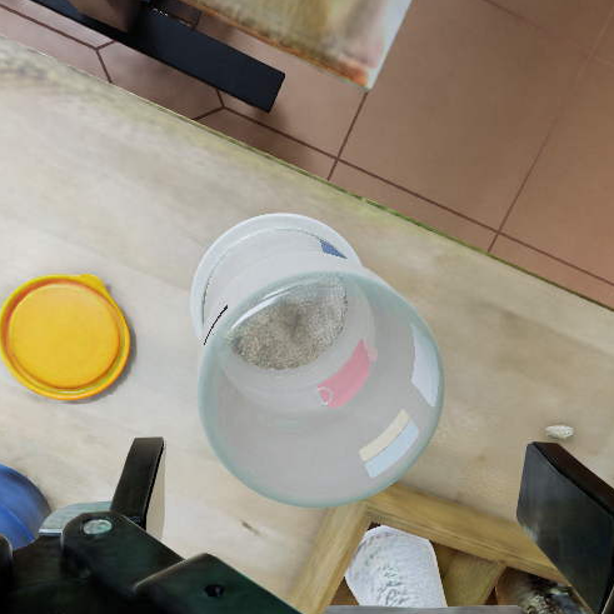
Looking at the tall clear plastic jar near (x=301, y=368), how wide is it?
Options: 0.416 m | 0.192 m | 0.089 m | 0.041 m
0.089 m
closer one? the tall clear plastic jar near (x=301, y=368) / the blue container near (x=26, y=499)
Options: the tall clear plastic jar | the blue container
the tall clear plastic jar
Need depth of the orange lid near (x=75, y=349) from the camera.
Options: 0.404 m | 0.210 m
0.404 m
